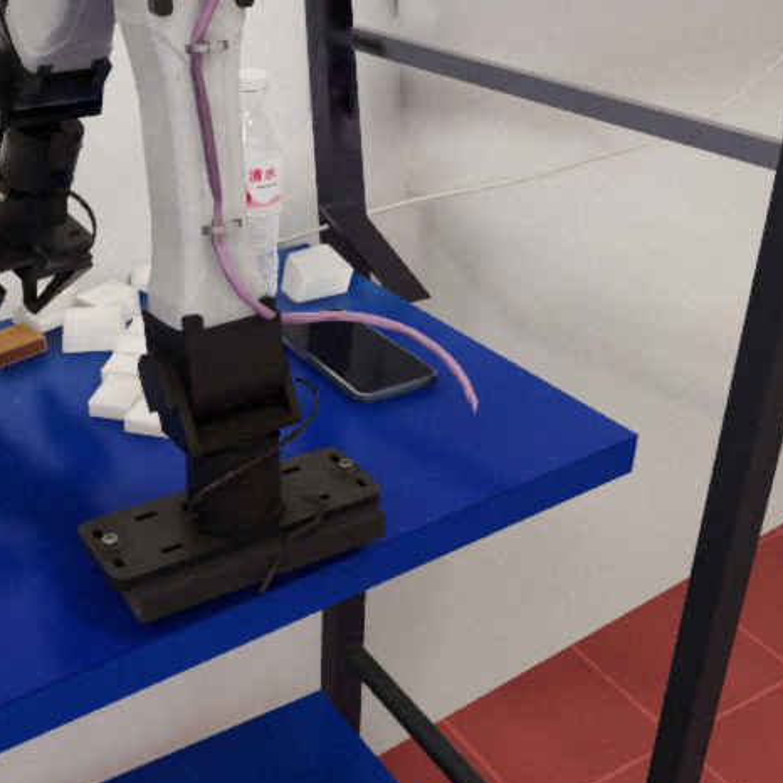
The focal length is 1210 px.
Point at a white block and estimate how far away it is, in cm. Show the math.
Position in the image: (311, 279)
Endpoints: (282, 279), (349, 265)
Size in pixels = √((349 - 282)² + (279 - 265)²) = 68 px
Actual size ≈ 6.9 cm
Depth = focal length · actual size / size in pixels = 1210 · 6.9 / 68 = 122.8 cm
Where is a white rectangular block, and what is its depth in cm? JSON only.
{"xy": [118, 400], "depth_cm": 98.4}
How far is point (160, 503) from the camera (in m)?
0.816
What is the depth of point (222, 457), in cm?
76.2
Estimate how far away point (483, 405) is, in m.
1.031
